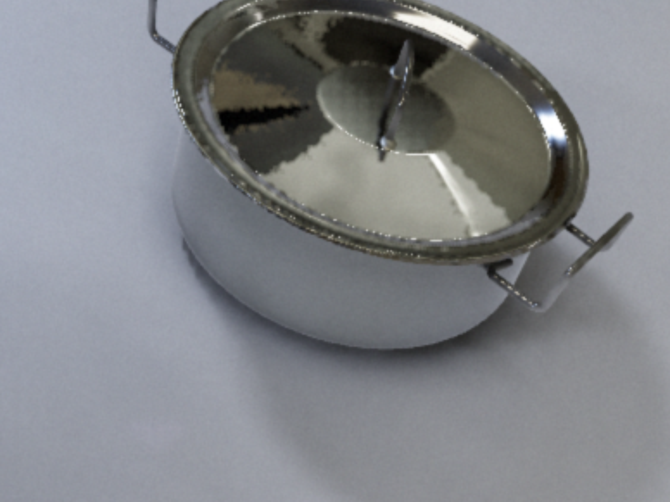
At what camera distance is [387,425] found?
0.28m

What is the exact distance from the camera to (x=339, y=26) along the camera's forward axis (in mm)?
324

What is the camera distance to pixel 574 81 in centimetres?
40.3

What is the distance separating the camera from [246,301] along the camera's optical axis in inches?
11.52

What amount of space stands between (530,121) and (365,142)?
0.05 meters

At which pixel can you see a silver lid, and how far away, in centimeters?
[297,69], 30.5 centimeters

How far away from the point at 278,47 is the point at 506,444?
4.27 inches

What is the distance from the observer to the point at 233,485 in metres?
0.26

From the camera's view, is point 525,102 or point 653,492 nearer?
point 653,492

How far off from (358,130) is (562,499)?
0.09m

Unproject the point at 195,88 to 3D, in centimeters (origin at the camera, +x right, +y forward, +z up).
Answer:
(-3.1, 28.9, 3.6)

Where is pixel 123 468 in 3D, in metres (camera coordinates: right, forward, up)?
(-0.042, 0.259, -0.043)

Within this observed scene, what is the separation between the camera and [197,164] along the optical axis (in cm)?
28.8

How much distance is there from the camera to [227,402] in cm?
27.7

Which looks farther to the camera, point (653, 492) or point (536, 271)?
point (536, 271)

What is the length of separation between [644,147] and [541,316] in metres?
0.09

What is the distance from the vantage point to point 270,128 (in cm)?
28.8

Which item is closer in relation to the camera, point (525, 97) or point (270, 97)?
point (270, 97)

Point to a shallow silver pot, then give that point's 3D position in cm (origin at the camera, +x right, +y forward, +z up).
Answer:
[308,301], at (-0.6, 28.4, -1.1)
